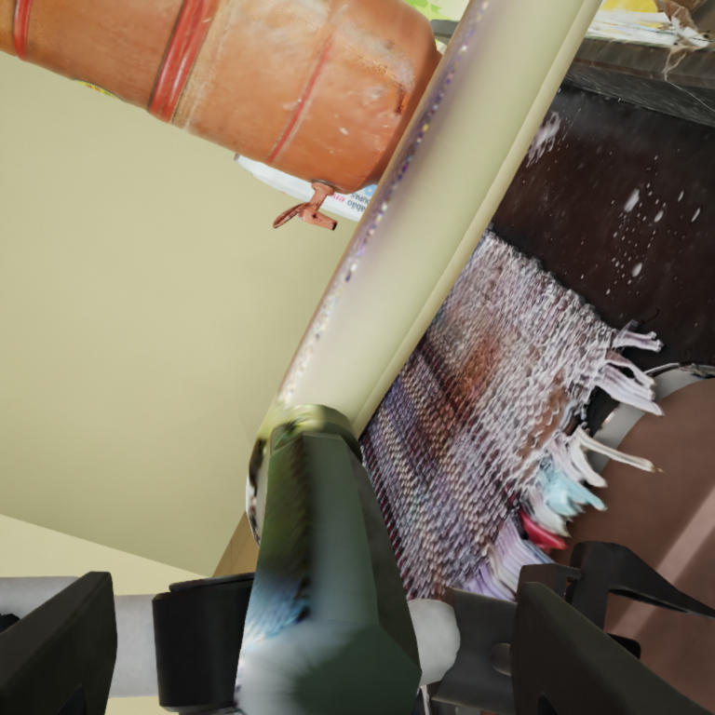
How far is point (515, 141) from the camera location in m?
0.142

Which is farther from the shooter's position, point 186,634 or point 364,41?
point 364,41

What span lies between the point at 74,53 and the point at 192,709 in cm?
61.6

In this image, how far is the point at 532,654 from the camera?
0.342 feet

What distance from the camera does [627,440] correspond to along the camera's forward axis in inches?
20.54

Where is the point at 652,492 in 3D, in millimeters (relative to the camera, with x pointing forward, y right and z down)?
(540, 194, 89)

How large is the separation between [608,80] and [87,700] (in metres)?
0.559

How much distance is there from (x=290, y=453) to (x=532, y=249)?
0.588 metres

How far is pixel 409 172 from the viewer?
0.472 feet

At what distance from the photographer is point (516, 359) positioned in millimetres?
633

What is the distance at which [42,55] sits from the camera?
0.777 metres

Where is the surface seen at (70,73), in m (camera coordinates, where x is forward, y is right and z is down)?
(0.797, -0.280, -0.277)

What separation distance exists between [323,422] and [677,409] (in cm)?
41.5

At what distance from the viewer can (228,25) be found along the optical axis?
2.433ft

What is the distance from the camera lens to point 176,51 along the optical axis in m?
0.750

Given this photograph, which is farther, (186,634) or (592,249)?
(592,249)

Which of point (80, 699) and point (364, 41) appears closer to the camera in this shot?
point (80, 699)

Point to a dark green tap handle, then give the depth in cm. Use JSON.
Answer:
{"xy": [333, 590], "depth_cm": 10.1}
